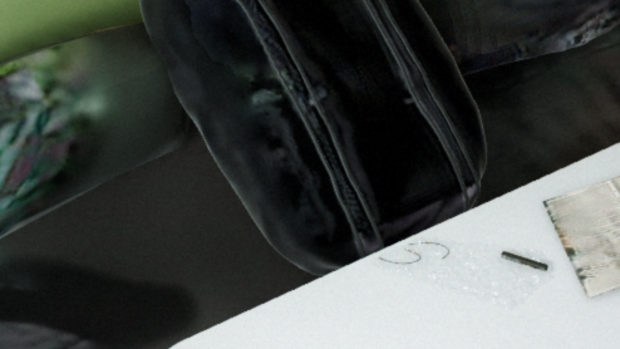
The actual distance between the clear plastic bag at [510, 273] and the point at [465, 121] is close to 0.28 m.
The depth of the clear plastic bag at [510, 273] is 4.00 m.
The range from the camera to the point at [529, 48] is 4.45 m.
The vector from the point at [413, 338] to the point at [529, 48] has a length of 0.66 m.
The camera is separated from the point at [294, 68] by 4.09 m.
